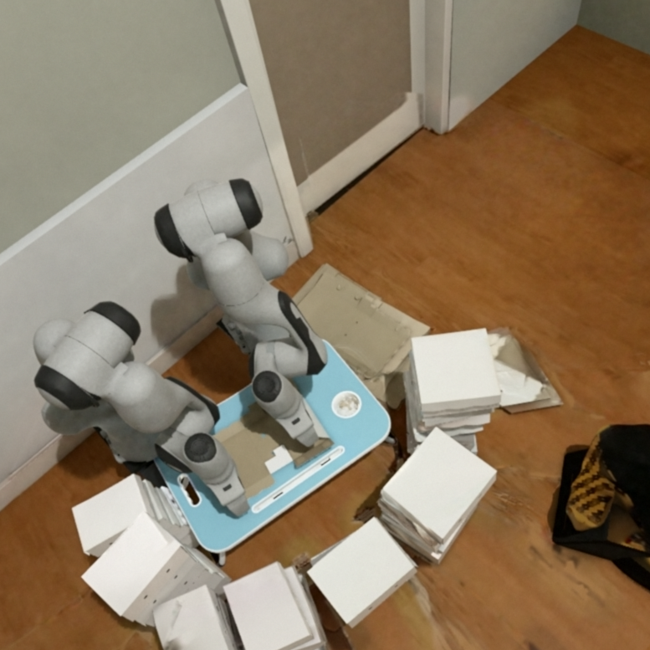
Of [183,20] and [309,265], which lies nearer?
[183,20]

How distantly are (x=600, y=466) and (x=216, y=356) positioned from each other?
1253mm

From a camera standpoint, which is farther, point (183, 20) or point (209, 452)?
point (183, 20)

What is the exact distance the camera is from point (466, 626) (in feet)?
5.264

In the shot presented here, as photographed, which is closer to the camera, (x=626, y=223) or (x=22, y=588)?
(x=22, y=588)

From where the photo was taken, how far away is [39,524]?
1.929 metres

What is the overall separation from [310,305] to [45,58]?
1.102 meters

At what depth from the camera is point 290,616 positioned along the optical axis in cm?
129.5

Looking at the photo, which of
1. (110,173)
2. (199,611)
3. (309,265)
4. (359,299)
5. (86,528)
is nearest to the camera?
(199,611)

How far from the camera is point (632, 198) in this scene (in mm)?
2272

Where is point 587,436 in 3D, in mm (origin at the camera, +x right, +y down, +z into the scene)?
(776, 329, 1829)

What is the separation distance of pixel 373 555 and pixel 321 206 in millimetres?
1454

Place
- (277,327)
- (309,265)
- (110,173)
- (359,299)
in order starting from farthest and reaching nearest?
1. (309,265)
2. (359,299)
3. (277,327)
4. (110,173)

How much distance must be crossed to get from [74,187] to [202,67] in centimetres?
43.7

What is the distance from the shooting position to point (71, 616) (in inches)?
69.48

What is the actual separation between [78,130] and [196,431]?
2.432 ft

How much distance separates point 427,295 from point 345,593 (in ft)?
3.647

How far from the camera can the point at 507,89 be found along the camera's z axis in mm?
2666

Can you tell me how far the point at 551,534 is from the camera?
169.6 cm

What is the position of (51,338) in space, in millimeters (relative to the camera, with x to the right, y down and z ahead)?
(-513, 26, 1194)

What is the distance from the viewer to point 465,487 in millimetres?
1369

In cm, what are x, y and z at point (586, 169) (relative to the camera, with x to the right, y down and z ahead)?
(97.9, -58.1, 237.6)

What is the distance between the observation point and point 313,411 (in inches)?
68.08
